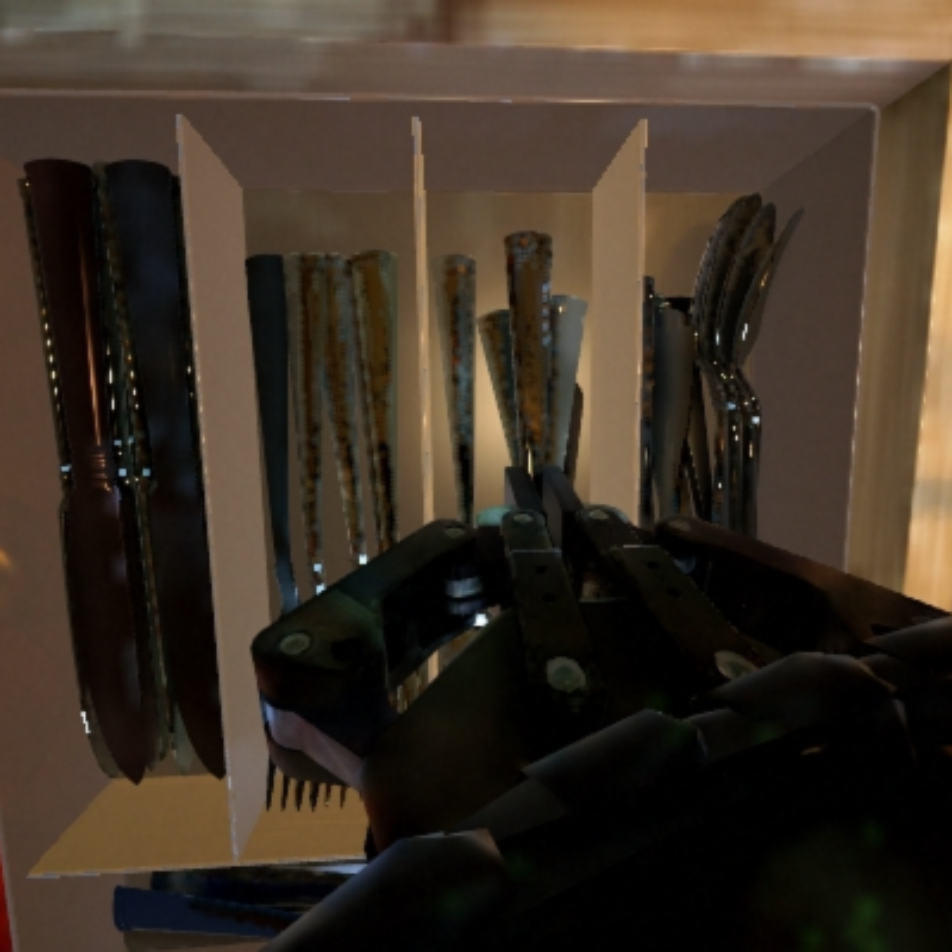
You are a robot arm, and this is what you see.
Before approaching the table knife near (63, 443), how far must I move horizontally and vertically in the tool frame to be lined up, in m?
left 0.169 metres and up 0.013 metres
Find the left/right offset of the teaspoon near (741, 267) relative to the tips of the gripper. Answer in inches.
right 3.3 inches
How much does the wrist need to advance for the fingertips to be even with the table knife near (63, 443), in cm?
approximately 2.0 centimetres
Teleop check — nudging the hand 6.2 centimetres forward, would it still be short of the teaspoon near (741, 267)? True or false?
false
